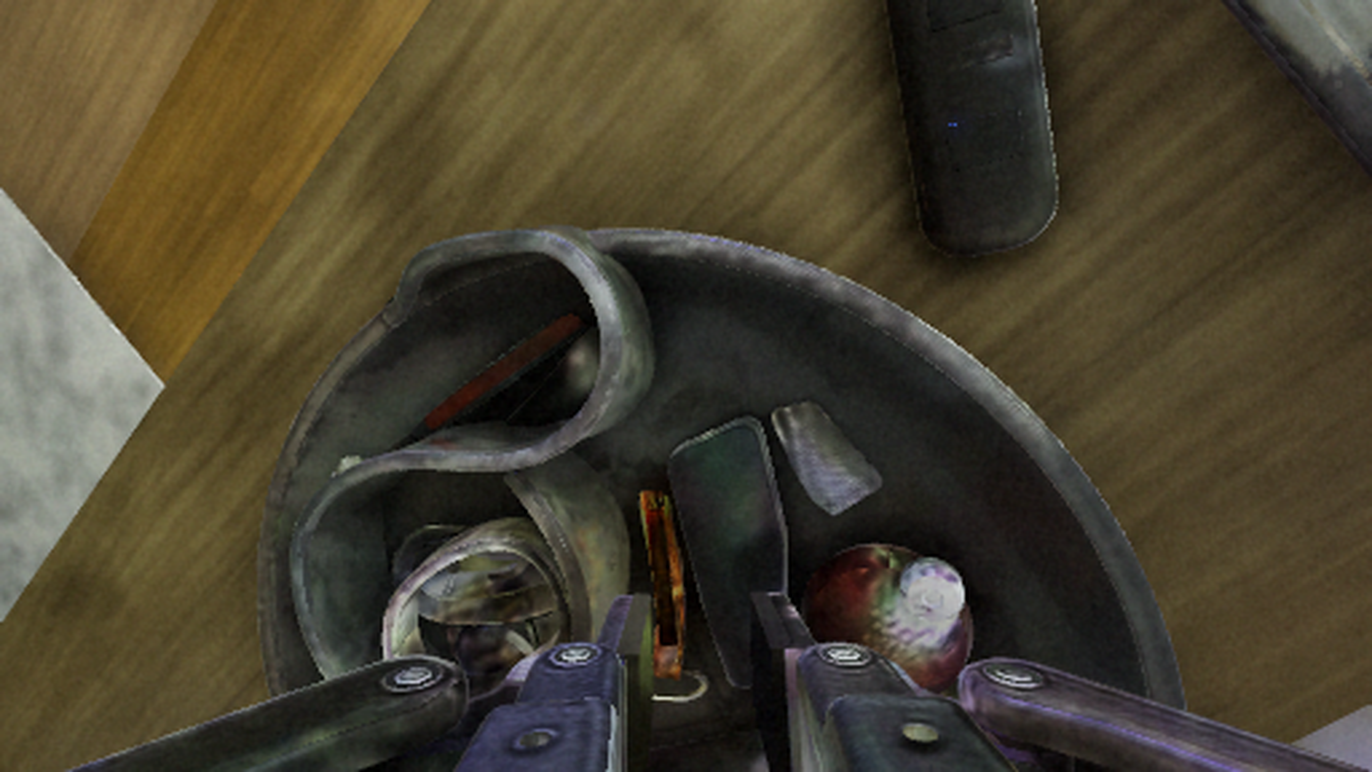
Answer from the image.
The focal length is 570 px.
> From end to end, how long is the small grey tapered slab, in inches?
Estimated 1.4 inches.
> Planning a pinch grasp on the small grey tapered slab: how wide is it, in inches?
Around 0.7 inches, I'd say.
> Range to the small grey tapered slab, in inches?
The camera is 6.7 inches from the small grey tapered slab.
